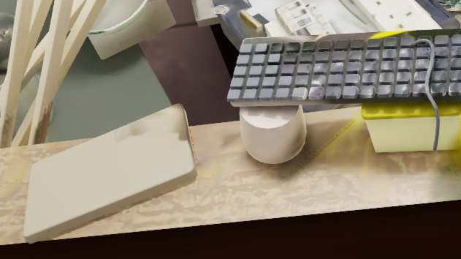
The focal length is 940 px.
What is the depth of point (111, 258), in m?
1.200
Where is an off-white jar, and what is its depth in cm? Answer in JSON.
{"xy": [259, 124], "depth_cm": 110.8}
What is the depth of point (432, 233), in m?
1.144
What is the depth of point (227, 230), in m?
1.140
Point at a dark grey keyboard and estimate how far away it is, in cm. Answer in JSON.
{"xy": [327, 56], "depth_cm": 111.9}
